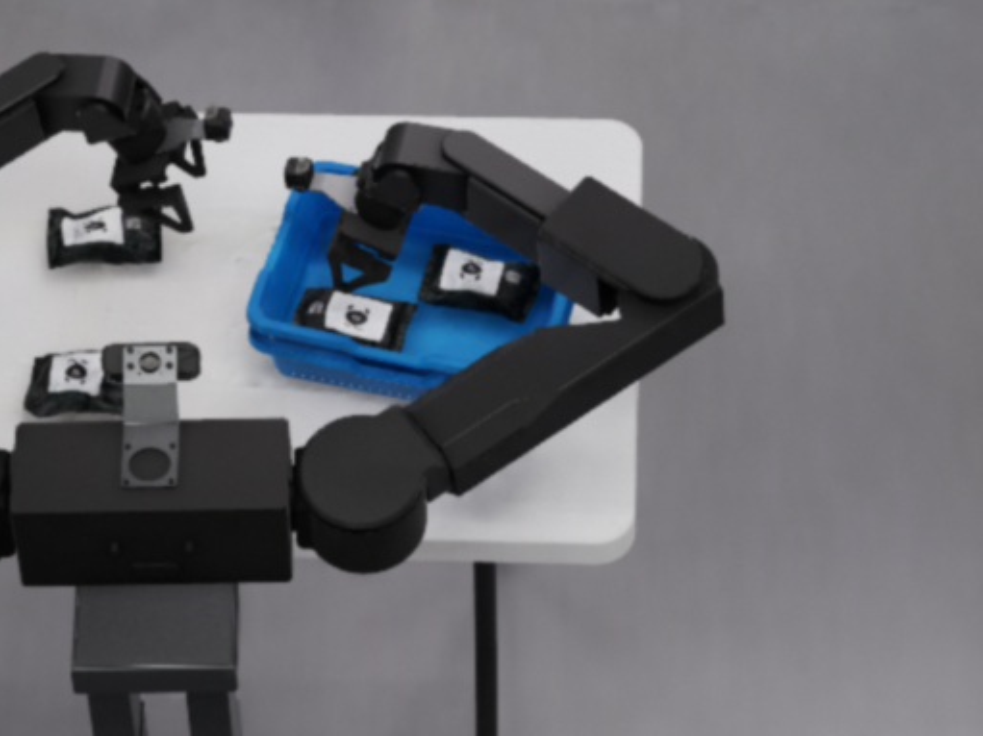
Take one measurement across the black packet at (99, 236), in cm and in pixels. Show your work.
Real span ~ 12.5 cm
Endpoints: (46, 238), (161, 234)
Apparent span = sqrt((161 - 46)**2 + (238 - 234)**2) = 115 px
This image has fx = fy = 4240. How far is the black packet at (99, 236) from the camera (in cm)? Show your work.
Depth = focal length * real span / apparent span = 4240 * 12.5 / 115 = 460.9 cm
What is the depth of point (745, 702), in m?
5.074
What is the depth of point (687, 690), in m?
5.087
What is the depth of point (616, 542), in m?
4.320
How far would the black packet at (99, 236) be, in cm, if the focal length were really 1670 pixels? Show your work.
Depth = focal length * real span / apparent span = 1670 * 12.5 / 115 = 181.5 cm
